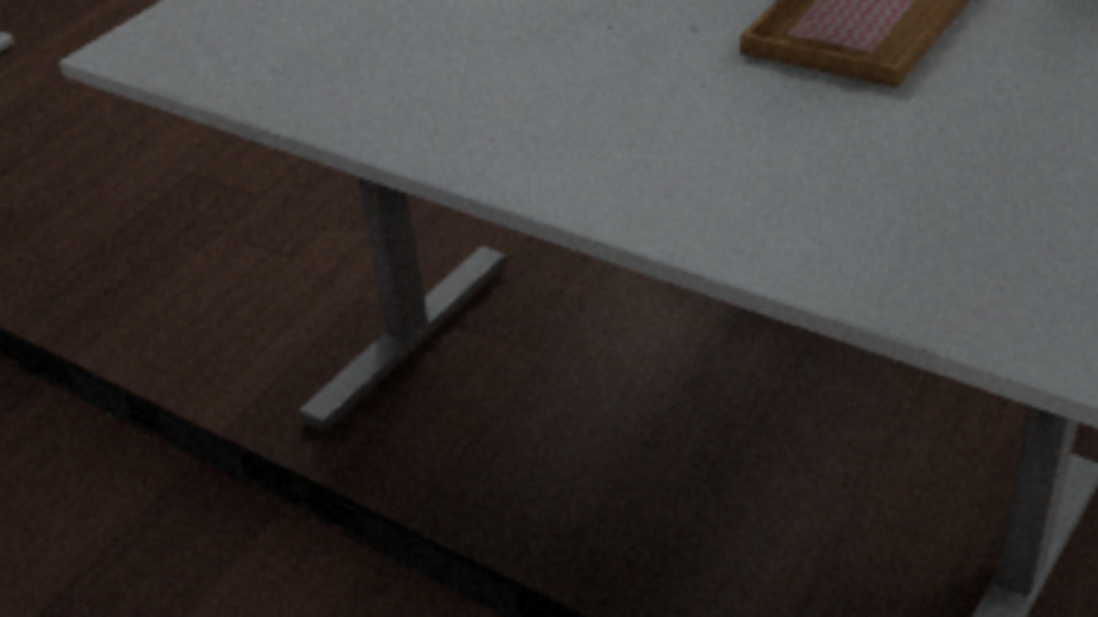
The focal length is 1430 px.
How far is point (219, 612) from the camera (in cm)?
214.3
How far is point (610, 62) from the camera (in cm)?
178.0
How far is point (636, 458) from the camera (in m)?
2.299
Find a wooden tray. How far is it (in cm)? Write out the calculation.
Pixel: (872, 77)
Edges: (739, 42), (899, 77)
Span in the image = √((899 - 739)² + (77 - 42)²) = 164 px
Physical span ≈ 20.0 cm
Distance = focal length · physical span / span in the image = 1430 · 20.0 / 164 = 174.4 cm
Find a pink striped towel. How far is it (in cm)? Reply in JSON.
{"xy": [863, 4], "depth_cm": 180.0}
